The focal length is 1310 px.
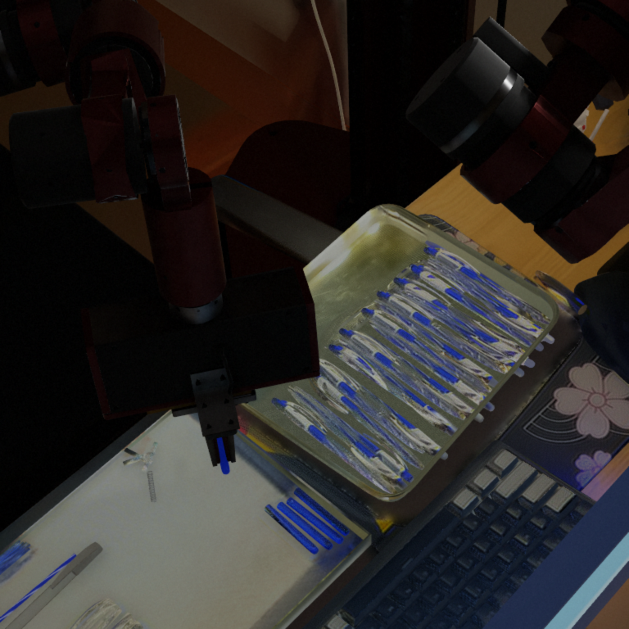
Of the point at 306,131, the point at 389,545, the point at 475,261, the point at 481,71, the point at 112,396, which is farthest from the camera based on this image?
the point at 306,131

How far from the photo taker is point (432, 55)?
153.0 cm

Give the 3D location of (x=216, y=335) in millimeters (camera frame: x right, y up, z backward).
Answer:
(-68, -14, -908)

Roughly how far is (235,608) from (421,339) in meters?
0.288

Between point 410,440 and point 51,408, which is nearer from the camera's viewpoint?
point 410,440

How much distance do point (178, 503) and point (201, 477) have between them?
0.092 ft

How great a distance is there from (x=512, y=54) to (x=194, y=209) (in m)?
0.220

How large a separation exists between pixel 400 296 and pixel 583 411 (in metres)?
0.185

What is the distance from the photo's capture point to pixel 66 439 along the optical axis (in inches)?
56.55

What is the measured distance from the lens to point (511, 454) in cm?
102.5

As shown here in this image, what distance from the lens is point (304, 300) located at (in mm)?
911

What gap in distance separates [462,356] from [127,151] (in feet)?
1.367

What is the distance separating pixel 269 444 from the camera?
3.516ft

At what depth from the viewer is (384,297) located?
1137 millimetres

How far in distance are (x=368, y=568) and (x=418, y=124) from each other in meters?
0.359

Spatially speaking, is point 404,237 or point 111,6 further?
point 404,237

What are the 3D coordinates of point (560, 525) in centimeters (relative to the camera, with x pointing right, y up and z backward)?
(18.4, -15.7, -97.6)

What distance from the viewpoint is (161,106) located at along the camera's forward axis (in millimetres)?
795

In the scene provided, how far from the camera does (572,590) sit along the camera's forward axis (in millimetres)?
587

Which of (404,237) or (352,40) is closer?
(404,237)

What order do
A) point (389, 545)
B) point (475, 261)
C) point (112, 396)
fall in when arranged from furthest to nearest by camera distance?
point (475, 261), point (389, 545), point (112, 396)

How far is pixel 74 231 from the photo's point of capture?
5.268 feet

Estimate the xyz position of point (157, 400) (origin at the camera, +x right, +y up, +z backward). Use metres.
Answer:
(-0.113, -0.062, -0.938)
